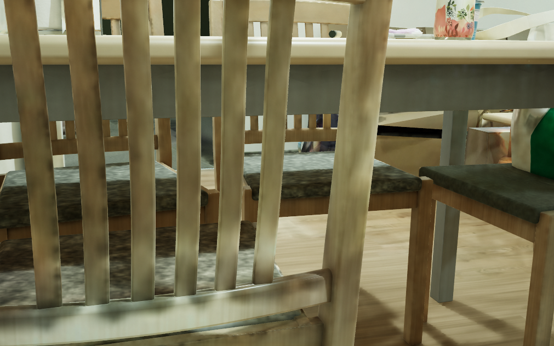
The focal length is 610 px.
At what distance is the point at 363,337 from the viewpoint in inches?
63.07

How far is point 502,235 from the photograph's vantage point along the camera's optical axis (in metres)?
2.447

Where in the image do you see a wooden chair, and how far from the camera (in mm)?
[63, 293], 786 mm

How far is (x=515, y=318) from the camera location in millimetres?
1724

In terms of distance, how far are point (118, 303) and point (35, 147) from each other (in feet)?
0.595

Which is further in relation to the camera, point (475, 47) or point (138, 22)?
point (475, 47)

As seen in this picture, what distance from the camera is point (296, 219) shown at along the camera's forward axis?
262.0 cm

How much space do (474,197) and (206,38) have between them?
848 mm

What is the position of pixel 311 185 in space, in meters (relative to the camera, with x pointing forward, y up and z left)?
(1.389, -0.030, -0.079)

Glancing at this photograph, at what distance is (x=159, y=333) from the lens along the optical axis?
2.082 feet

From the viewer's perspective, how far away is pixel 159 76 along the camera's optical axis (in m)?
0.785

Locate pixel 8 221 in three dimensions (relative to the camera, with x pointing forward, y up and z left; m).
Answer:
(1.142, -0.091, 0.506)

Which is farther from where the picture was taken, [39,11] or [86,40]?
[39,11]

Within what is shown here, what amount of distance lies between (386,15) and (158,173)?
37.85 inches

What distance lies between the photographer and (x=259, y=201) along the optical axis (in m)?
0.639

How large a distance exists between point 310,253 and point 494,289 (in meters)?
0.644

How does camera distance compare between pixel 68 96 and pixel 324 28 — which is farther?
pixel 324 28

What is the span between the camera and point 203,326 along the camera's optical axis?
0.649m
